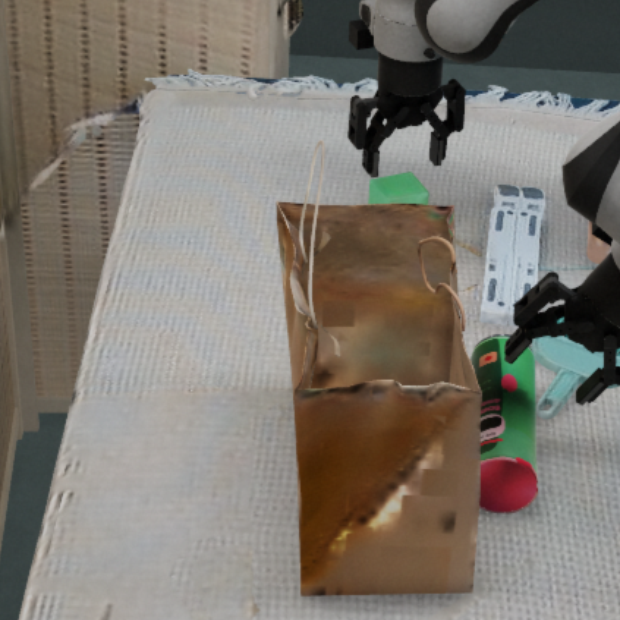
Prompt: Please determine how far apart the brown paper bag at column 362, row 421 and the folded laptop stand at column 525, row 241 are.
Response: 2.1 ft

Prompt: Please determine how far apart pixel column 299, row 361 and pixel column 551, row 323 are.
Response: 0.8 ft

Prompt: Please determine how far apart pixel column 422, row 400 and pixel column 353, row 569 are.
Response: 0.7 ft

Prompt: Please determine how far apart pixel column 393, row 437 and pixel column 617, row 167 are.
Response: 1.0 ft

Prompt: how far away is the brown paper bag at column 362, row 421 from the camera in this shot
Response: 4.8 ft

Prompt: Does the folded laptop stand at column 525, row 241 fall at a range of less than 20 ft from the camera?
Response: yes

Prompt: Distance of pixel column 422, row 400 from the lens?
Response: 4.7 ft

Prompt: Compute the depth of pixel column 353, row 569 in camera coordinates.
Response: 5.2 ft

